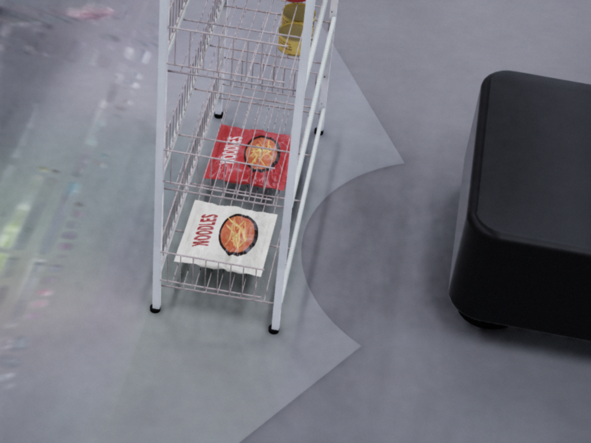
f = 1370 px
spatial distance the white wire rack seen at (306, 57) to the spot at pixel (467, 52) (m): 1.4
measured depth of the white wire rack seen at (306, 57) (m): 2.3
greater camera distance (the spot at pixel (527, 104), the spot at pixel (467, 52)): spot at pixel (467, 52)
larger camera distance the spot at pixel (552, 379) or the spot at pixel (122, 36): spot at pixel (122, 36)
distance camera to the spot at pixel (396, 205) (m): 3.1
